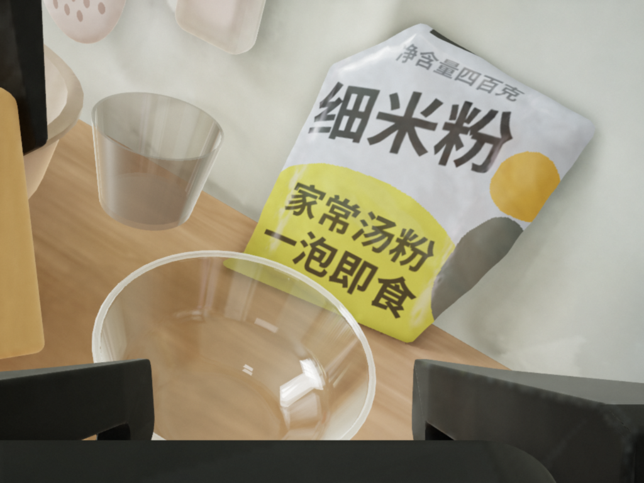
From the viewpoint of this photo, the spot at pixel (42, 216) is 15.2 in away.
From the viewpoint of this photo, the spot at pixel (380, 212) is 14.3 in away.
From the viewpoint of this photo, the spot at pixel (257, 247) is 15.9 in away.
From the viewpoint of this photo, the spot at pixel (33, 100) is 5.4 in away.
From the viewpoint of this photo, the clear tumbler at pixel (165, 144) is 17.2 in away.
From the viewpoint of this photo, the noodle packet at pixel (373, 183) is 14.2 in away.
